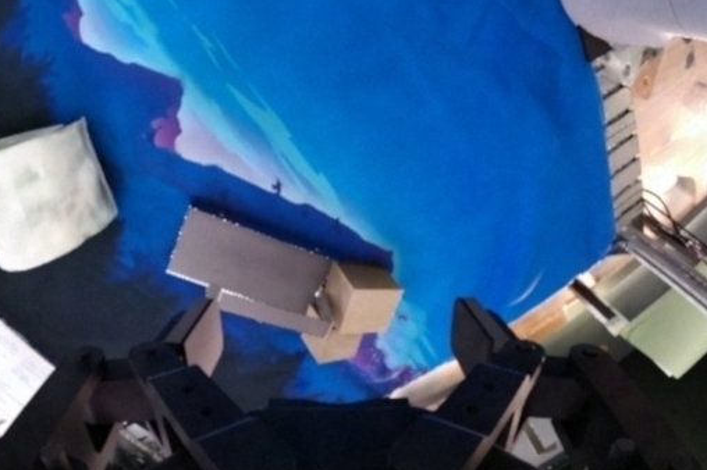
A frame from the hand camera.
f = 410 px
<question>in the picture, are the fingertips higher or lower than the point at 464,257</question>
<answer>Lower</answer>
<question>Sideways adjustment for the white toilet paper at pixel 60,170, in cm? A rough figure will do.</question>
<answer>Left 24cm</answer>
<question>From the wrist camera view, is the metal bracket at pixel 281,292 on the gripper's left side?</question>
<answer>Yep</answer>
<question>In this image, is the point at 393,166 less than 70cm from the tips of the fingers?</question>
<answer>Yep</answer>
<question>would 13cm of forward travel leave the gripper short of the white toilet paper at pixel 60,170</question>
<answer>Yep</answer>
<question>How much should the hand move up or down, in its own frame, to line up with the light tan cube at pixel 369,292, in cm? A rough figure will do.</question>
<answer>Down 9cm</answer>
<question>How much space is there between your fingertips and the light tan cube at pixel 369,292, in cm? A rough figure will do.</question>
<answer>27cm</answer>
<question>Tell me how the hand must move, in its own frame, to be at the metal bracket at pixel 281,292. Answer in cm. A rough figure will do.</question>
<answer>Left 6cm; down 11cm; forward 30cm</answer>
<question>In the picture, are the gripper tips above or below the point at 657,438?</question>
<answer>Above</answer>
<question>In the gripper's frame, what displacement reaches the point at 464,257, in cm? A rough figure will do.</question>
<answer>Right 16cm; down 8cm; forward 34cm</answer>
